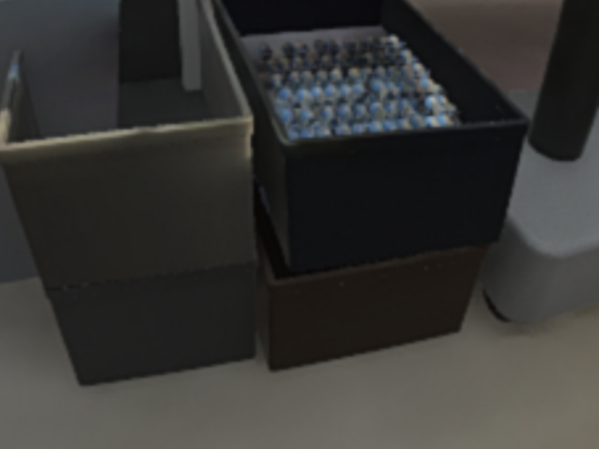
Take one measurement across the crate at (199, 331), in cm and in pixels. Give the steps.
Real size ≈ 33.0 cm
Edges: (63, 338), (255, 305)
Size in pixels = √((255 - 63)² + (338 - 305)²) = 195 px
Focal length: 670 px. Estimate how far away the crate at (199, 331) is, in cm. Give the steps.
Depth = focal length · real size / size in pixels = 670 · 33.0 / 195 = 113.4 cm
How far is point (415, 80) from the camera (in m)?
1.215
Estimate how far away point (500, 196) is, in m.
1.049
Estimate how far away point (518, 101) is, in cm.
147.8
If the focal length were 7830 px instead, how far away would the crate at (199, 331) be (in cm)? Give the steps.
Depth = focal length · real size / size in pixels = 7830 · 33.0 / 195 = 1325.1 cm
